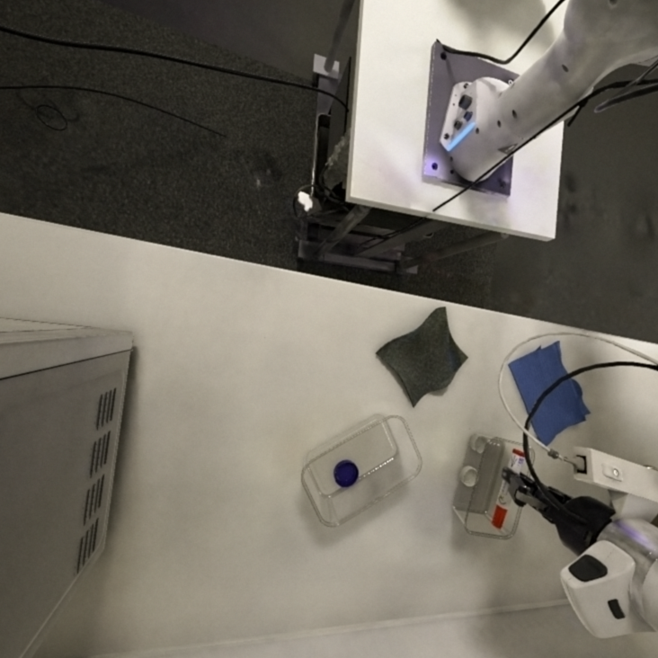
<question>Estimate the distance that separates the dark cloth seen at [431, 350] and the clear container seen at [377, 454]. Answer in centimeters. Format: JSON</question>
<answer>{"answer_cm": 20}</answer>
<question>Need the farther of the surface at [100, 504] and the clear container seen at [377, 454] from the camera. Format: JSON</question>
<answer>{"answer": "clear container seen at [377, 454]"}</answer>
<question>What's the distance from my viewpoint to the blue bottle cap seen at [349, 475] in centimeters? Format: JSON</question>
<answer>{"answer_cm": 48}</answer>
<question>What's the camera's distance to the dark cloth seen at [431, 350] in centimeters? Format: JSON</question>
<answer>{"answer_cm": 50}</answer>
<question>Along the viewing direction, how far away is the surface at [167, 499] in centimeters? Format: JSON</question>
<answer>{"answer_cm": 41}</answer>
